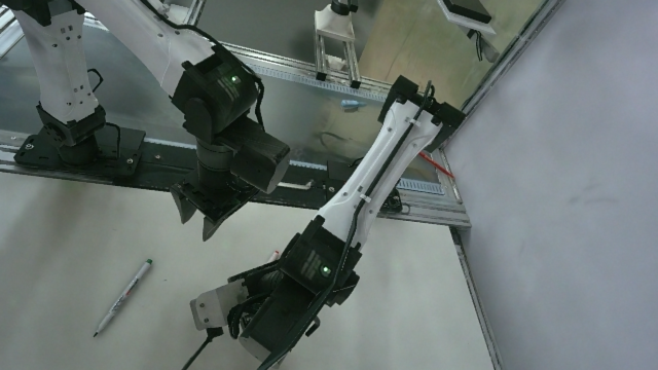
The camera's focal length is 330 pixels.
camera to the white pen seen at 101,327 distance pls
About 50.2 cm
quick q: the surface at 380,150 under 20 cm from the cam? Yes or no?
No
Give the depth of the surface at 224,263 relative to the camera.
About 62.6 cm
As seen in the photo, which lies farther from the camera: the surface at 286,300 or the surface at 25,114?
The surface at 25,114
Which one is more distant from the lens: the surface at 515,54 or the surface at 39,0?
The surface at 515,54
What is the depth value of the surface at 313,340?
About 59.1 cm
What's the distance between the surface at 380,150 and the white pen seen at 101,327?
About 50.0 cm
